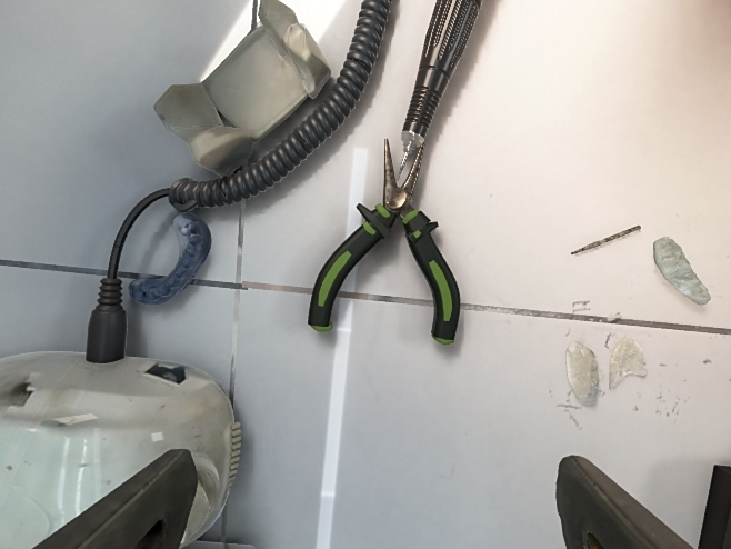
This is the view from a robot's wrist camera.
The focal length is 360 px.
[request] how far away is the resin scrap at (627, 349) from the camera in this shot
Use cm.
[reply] I'd estimate 20.7 cm.
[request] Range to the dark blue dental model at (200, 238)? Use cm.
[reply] Maybe 19.8 cm.
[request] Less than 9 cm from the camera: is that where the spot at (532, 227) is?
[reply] No
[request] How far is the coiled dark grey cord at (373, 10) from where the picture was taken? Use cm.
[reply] Somewhere near 18.6 cm.
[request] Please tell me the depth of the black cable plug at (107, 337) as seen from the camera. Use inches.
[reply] Its depth is about 7.4 in.
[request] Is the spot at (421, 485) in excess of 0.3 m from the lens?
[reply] No
